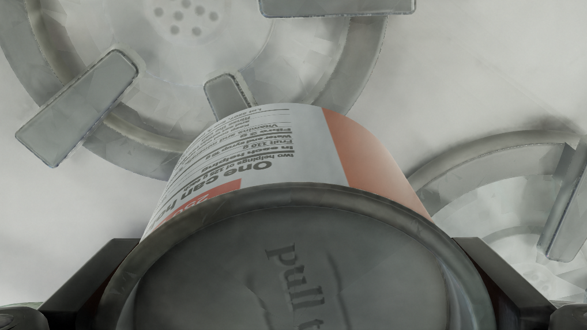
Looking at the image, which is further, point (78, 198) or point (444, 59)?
point (78, 198)

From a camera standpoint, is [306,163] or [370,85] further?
[370,85]

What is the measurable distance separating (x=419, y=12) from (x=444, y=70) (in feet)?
0.076

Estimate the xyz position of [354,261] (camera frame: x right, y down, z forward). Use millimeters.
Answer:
(11, 17, 96)

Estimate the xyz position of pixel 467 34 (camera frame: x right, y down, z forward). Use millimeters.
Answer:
(61, -46, 192)

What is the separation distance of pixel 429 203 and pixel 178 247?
133mm

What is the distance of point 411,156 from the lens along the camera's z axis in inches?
8.31

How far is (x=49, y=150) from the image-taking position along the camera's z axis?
0.182 metres

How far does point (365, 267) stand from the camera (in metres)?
0.097

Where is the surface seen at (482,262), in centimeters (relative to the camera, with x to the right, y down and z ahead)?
(3.4, 1.8, 9.9)

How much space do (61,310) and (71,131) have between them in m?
0.111

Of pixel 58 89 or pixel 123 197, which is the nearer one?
pixel 58 89

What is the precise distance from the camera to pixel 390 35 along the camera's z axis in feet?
0.631

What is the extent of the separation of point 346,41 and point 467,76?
0.161 feet

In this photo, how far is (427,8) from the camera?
0.189 m

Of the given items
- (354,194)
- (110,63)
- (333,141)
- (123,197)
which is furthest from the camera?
(123,197)

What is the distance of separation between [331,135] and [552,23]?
124 millimetres

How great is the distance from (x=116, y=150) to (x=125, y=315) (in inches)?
4.52

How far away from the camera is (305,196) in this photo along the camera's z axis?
79 millimetres

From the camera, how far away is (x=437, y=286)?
9.9cm

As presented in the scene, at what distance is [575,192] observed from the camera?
0.189 meters

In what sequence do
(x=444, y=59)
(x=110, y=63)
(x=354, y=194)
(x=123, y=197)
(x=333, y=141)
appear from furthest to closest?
(x=123, y=197) → (x=444, y=59) → (x=110, y=63) → (x=333, y=141) → (x=354, y=194)

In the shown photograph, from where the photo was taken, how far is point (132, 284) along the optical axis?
0.083 meters
